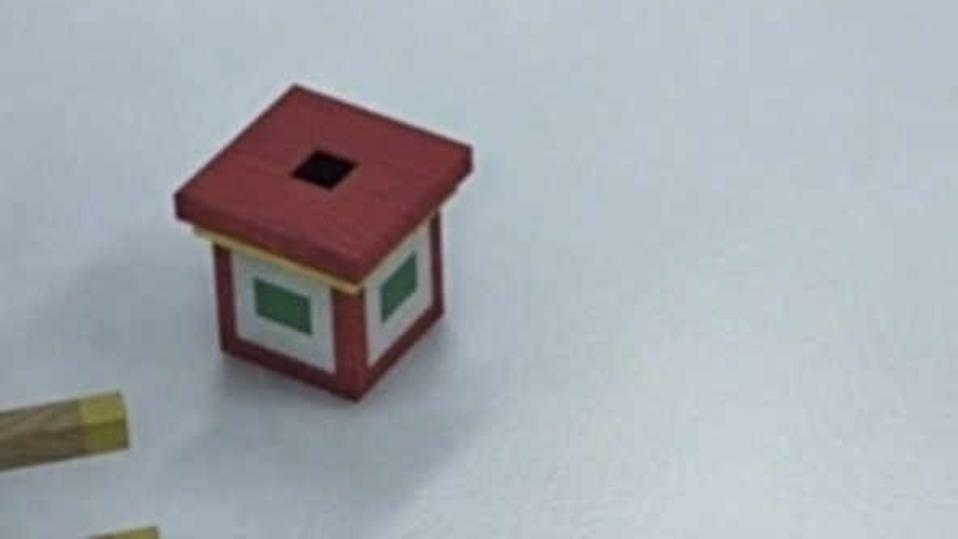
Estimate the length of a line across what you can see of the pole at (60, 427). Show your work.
True size ≈ 1.7 cm
Edge pixels: (56, 401), (66, 459)
Size in the image = sqrt((66 - 56)^2 + (459 - 401)^2) = 59 px
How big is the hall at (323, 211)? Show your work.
True size ≈ 9.0 cm
Edge pixels: (268, 368), (360, 107)
Size in the image = sqrt((360 - 268)^2 + (368 - 107)^2) = 277 px
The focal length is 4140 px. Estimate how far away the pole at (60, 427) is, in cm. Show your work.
Depth = focal length * true size / size in the image = 4140 * 1.7 / 59 = 119.3 cm
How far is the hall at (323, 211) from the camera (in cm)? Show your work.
Depth = focal length * true size / size in the image = 4140 * 9.0 / 277 = 134.5 cm
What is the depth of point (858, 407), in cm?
133.7
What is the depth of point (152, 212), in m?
1.421
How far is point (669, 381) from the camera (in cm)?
134.8
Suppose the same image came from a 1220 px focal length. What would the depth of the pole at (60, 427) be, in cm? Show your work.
Depth = focal length * true size / size in the image = 1220 * 1.7 / 59 = 35.2 cm
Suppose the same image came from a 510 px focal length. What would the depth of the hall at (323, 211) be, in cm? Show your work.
Depth = focal length * true size / size in the image = 510 * 9.0 / 277 = 16.6 cm
